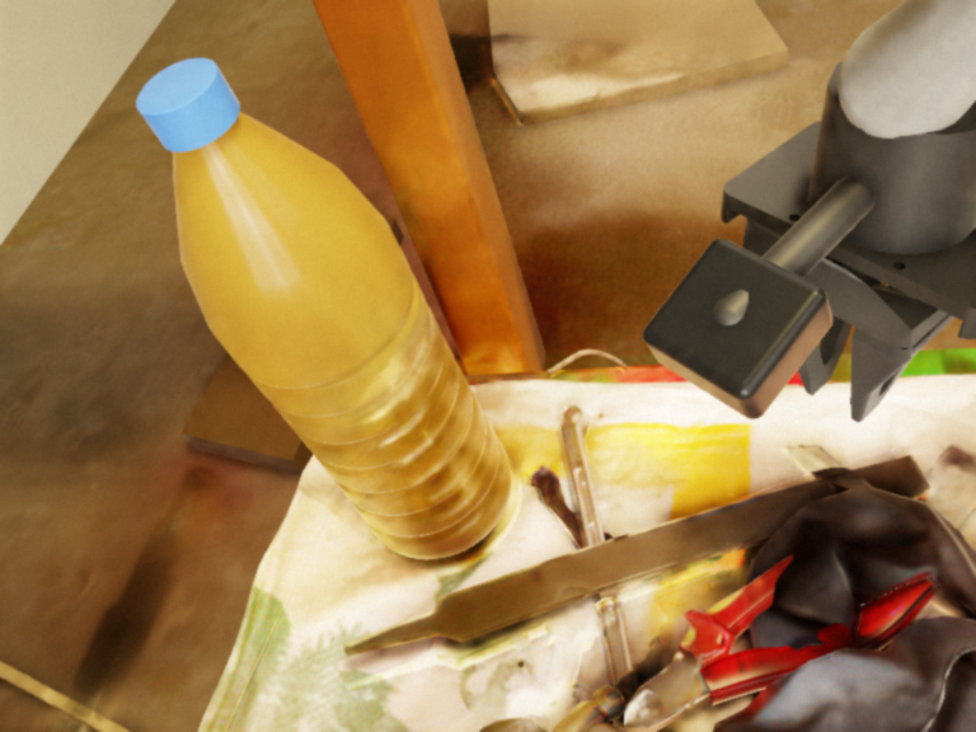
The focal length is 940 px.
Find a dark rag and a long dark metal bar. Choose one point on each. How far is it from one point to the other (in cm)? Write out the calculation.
Dark rag: pixel (854, 540), depth: about 42.9 cm
Long dark metal bar: pixel (778, 507), depth: about 46.2 cm
Difference in the image plane: about 2.7 cm
Depth difference = 46.2 - 42.9 = 3.3 cm
Total distance = sqrt(difference in the image plane^2 + depth difference^2) = sqrt(2.7^2 + 3.3^2) = 4.3 cm
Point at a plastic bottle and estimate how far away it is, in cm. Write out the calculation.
Position in the image: (352, 336)
Opposite edges: (257, 387), (421, 289)
Apparent size = sqrt((421 - 257)^2 + (387 - 289)^2) = 191 px
Real size: about 8.1 cm
Depth = focal length * real size / apparent size = 940 * 8.1 / 191 = 39.9 cm
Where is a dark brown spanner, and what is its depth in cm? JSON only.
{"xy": [562, 514], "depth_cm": 50.1}
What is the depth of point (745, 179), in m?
0.348
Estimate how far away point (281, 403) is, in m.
0.402
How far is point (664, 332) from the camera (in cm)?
29.1
